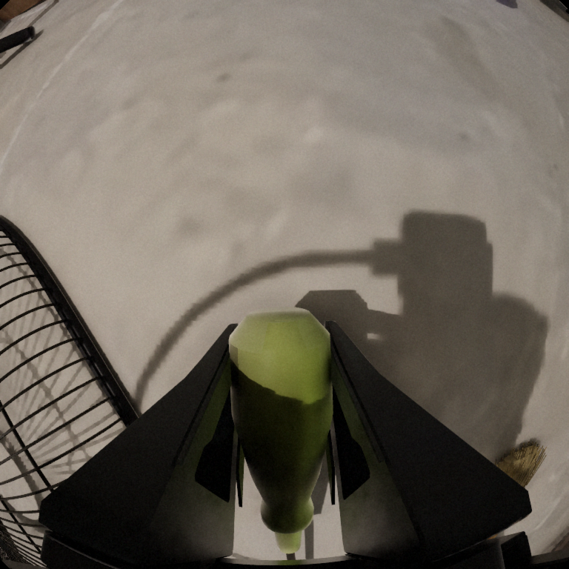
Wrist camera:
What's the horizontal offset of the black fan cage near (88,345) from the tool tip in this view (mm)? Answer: 101 millimeters to the left or so.
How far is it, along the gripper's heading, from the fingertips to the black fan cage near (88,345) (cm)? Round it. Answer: Still 1 centimeter.
